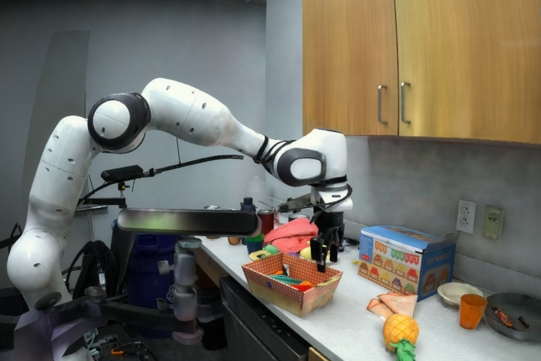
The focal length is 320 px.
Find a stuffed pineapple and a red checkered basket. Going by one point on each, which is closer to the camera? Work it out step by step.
Stuffed pineapple: pixel (402, 344), depth ~ 63.4 cm
Red checkered basket: pixel (295, 305), depth ~ 84.5 cm
Comparison: 63.4 < 84.5
Closer: stuffed pineapple
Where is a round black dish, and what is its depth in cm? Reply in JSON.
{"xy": [537, 329], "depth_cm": 67.5}
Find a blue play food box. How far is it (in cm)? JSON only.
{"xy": [422, 262], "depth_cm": 89.2}
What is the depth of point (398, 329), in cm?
66.4
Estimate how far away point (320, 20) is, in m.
1.005
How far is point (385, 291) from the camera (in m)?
1.010
